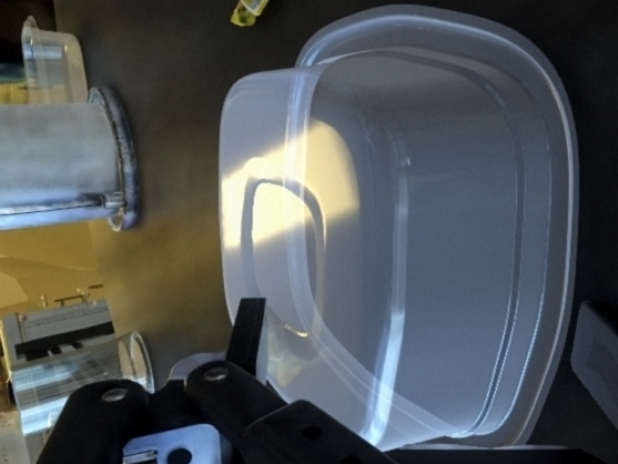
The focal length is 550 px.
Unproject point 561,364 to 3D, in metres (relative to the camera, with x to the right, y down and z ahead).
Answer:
(0.082, 0.043, 0.178)

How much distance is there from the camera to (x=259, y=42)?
1.048ft

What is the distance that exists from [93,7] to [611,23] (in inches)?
24.57

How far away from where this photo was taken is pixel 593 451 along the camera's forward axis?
17.2cm

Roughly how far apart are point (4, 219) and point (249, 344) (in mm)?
557

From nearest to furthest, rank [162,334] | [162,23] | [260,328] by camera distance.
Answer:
[260,328]
[162,23]
[162,334]

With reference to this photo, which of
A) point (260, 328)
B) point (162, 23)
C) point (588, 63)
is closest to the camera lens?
point (260, 328)

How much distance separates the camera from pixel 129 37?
1.776 ft

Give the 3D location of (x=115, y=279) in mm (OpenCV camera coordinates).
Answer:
(-282, 70, 815)

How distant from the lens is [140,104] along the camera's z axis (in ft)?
1.799

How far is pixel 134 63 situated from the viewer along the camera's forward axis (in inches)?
21.29

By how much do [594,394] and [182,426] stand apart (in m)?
0.106

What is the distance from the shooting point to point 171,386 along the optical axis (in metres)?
0.115

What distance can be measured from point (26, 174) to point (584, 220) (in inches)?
21.94

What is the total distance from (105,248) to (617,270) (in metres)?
0.788

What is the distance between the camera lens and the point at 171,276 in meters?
0.558

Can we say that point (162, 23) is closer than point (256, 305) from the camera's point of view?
No

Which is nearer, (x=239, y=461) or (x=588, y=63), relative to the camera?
(x=239, y=461)

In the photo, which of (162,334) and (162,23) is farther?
(162,334)

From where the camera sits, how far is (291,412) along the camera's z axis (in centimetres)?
9.1

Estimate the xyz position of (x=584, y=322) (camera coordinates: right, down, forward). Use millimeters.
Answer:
(75, 25, 149)

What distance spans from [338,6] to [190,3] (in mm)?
186

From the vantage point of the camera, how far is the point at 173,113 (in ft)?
1.534
